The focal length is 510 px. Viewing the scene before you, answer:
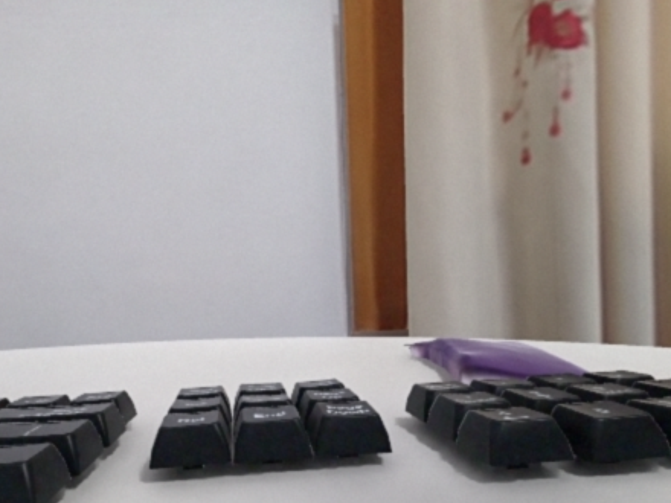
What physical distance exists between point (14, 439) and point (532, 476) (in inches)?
4.37

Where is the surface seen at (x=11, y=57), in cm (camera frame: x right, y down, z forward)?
(-40.0, -23.3, 61.8)

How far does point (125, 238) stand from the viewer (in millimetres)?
612

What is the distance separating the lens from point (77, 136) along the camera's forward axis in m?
0.62

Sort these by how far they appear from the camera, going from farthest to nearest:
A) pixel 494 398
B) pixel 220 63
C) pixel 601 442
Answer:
pixel 220 63, pixel 494 398, pixel 601 442

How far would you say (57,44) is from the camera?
0.62 meters

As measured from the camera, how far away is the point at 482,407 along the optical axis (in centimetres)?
12.5

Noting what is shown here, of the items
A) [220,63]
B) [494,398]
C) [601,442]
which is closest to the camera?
[601,442]

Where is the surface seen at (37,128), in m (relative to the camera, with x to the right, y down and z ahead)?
(-0.369, -0.147, 0.613)

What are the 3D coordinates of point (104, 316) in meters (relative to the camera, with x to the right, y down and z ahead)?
(-0.288, 0.082, 0.600)

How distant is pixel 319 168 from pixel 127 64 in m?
0.27

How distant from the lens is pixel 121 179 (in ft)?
2.03

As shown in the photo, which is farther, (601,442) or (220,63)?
(220,63)

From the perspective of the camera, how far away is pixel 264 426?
0.11 metres

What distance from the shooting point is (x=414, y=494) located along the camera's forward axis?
0.10 m

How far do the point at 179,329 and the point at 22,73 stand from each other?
36.6 cm

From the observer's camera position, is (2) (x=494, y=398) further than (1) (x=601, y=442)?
Yes

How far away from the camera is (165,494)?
3.86 inches

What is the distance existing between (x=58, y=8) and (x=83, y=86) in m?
0.10

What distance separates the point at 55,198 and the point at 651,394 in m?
0.64

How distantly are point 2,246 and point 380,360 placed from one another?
21.03 inches

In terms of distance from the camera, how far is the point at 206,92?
63.9 cm
